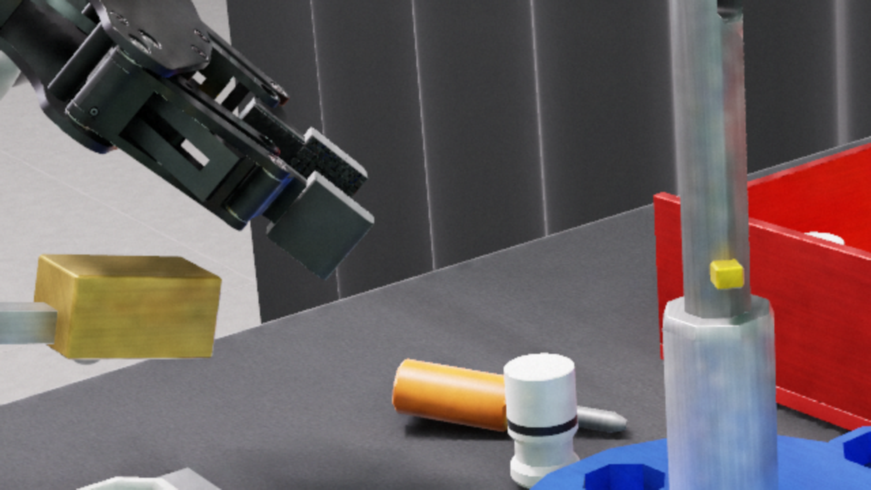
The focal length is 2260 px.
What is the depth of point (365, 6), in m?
2.26
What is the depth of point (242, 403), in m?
0.65
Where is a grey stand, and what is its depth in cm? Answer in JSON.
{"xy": [154, 324], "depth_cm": 52.3}
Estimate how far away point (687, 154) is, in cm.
46.7
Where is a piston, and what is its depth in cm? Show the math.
Location: (543, 423)
Endpoints: (507, 422), (577, 418)
Span in pixels = sqrt((577 - 507)^2 + (422 - 418)^2) = 70 px
True span ≈ 1.8 cm
Distance = focal length * true span / span in pixels = 2260 * 1.8 / 70 = 58.1 cm
